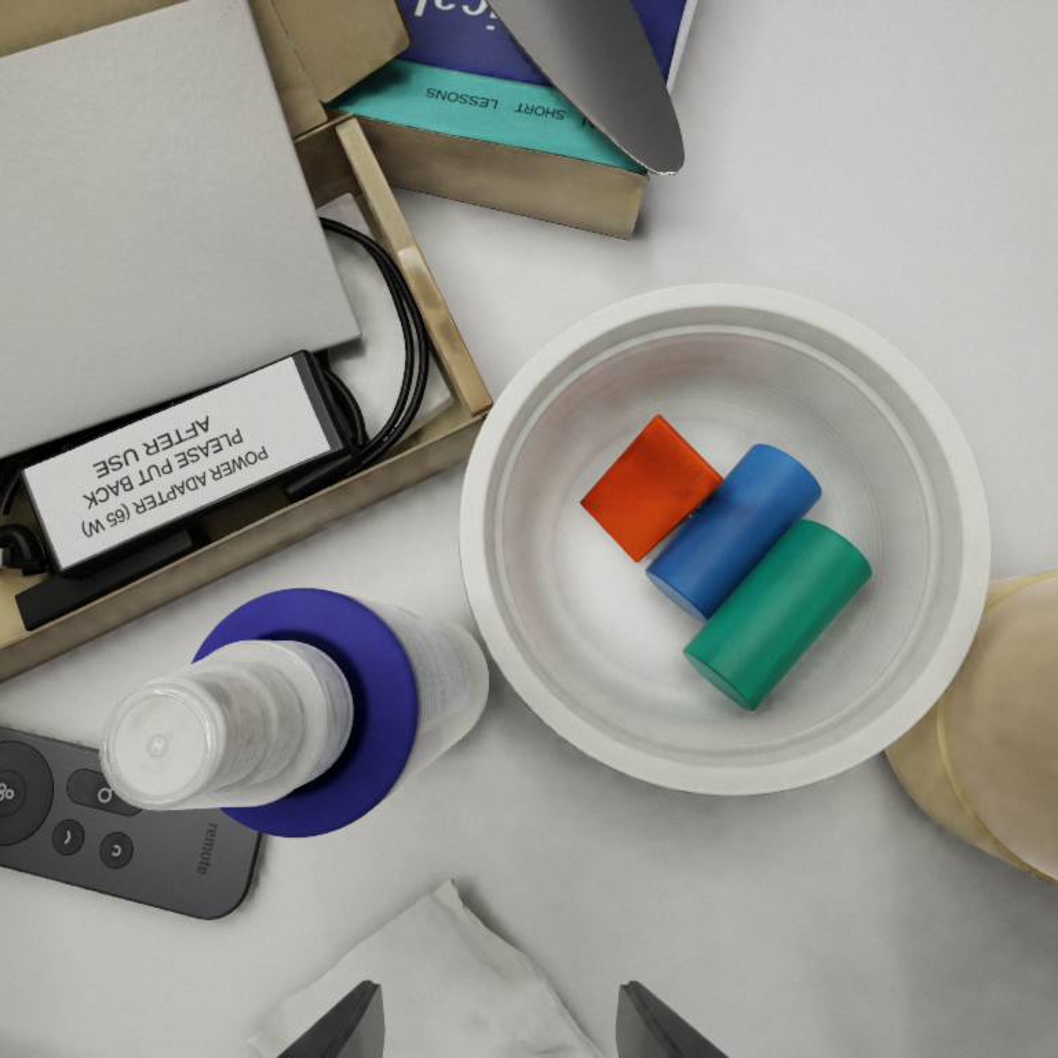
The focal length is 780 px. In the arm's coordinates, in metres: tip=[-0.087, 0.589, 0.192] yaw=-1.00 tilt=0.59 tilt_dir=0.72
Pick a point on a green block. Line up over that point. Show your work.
Green block: pixel (801, 566)
Where the gripper would land: (543, 785)
Error right in the picture ≈ 0.084 m
Error up in the picture ≈ 0.076 m
Picture right, in the arm's axes = (cos(yaw), sin(yaw)) = (cos(-1.00), sin(-1.00)) = (0.540, -0.841)
Picture up, in the arm's axes = (-sin(yaw), cos(yaw)) = (0.841, 0.540)
Move = error right × picture right + error up × picture up = 0.084 × (0.540, -0.841) + 0.076 × (0.841, 0.540) = (0.109, -0.030) m
Target = tip + move = (-0.087, 0.589) + (0.109, -0.030) = (0.022, 0.559) m
Distance to move = √(0.109² + (-0.030)²) = 0.113 m
Lined up to begin with (within 0.02 m)? 0.113 ≥ 0.02, so no
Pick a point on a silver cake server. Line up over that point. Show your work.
Silver cake server: pixel (575, 48)
Where the gripper would land: (543, 785)
Error right in the picture ≈ 0.016 m
Error up in the picture ≈ 0.257 m
Picture right, in the arm's axes = (cos(yaw), sin(yaw)) = (cos(-1.00), sin(-1.00)) = (0.540, -0.841)
Picture up, in the arm's axes = (-sin(yaw), cos(yaw)) = (0.841, 0.540)
Move = error right × picture right + error up × picture up = 0.016 × (0.540, -0.841) + 0.257 × (0.841, 0.540) = (0.225, 0.125) m
Target = tip + move = (-0.087, 0.589) + (0.225, 0.125) = (0.138, 0.714) m
Distance to move = √(0.225² + 0.125²) = 0.257 m
Lined up to begin with (within 0.02 m)? 0.257 ≥ 0.02, so no
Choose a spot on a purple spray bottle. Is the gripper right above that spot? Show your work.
Purple spray bottle: pixel (419, 675)
Where the gripper would land: (543, 785)
Error right in the picture ≈ -0.021 m
Error up in the picture ≈ 0.045 m
Picture right, in the arm's axes = (cos(yaw), sin(yaw)) = (cos(-1.00), sin(-1.00)) = (0.540, -0.841)
Picture up, in the arm's axes = (-sin(yaw), cos(yaw)) = (0.841, 0.540)
Move = error right × picture right + error up × picture up = -0.021 × (0.540, -0.841) + 0.045 × (0.841, 0.540) = (0.027, 0.042) m
Target = tip + move = (-0.087, 0.589) + (0.027, 0.042) = (-0.060, 0.631) m
Distance to move = √(0.027² + 0.042²) = 0.050 m
Lined up (within 0.02 m)? 0.050 ≥ 0.02, so no
